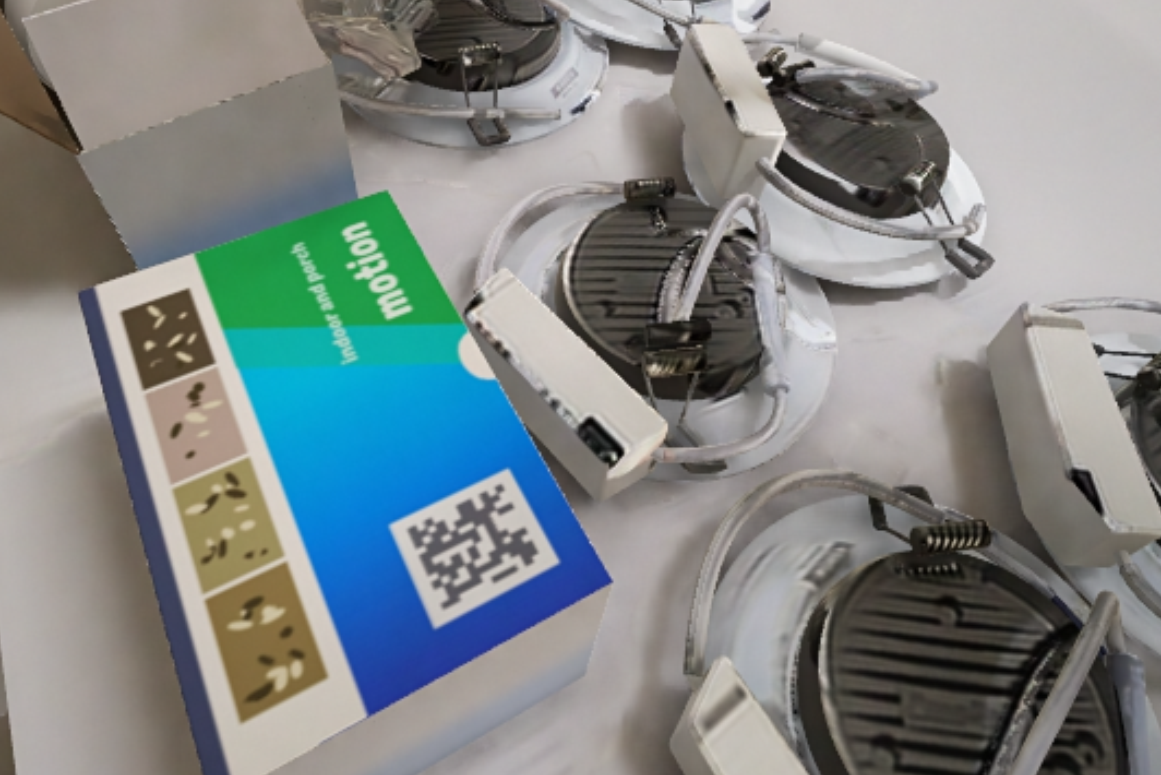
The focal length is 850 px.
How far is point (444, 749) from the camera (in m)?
0.200
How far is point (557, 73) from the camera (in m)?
0.361
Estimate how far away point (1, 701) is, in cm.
45.4
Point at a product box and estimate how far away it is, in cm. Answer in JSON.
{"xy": [400, 529], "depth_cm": 17.0}
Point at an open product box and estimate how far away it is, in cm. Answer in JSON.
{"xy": [142, 92], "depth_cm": 22.8}
